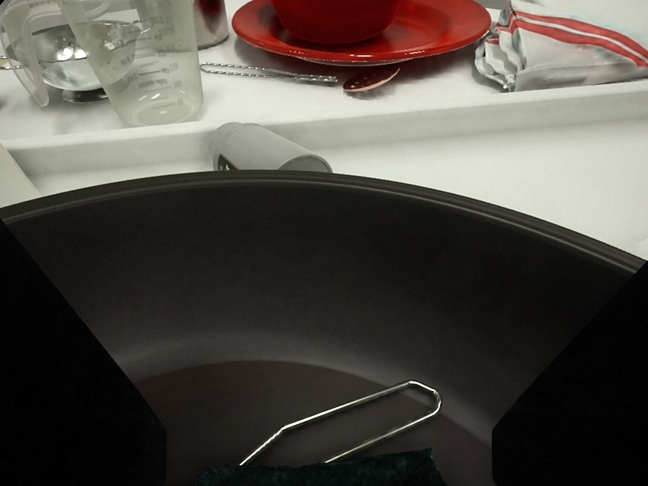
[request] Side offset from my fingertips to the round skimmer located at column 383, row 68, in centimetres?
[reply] 5.6cm to the right, roughly.
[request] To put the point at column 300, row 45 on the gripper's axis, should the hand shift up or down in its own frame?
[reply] It's up in the gripper's frame.
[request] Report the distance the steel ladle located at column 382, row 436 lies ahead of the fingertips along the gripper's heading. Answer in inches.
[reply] About 1.3in.
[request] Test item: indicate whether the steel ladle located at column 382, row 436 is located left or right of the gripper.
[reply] From what I can see, right.
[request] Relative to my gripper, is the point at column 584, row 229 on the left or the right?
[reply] Should be right.
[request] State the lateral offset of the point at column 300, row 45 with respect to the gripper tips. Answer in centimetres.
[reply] Around 1.8cm to the left.
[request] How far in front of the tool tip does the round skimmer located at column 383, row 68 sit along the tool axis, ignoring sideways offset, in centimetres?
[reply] Roughly 23.9cm.
